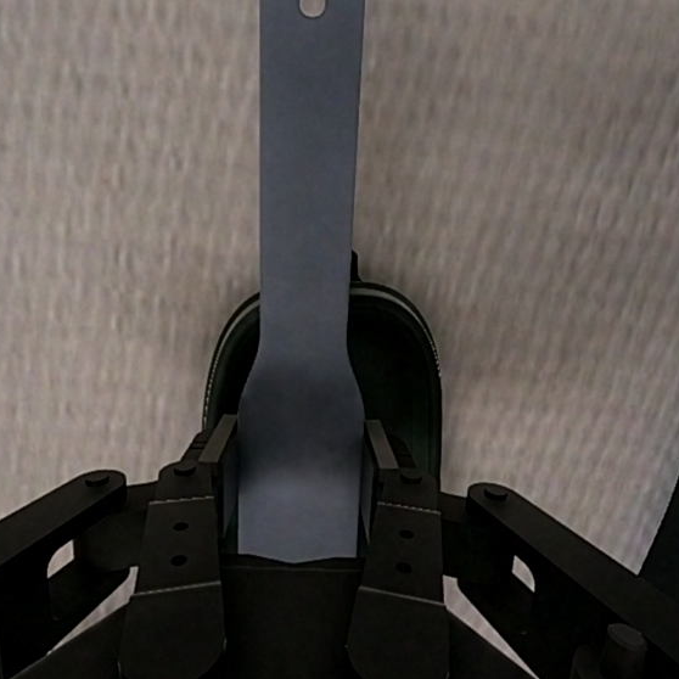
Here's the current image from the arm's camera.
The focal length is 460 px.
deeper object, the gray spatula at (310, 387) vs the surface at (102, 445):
The surface at (102, 445).
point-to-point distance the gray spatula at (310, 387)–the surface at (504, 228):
10 centimeters.
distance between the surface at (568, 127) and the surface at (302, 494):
16 centimeters.
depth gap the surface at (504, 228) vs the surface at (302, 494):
4 centimeters.
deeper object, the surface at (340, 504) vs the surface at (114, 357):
The surface at (114, 357).
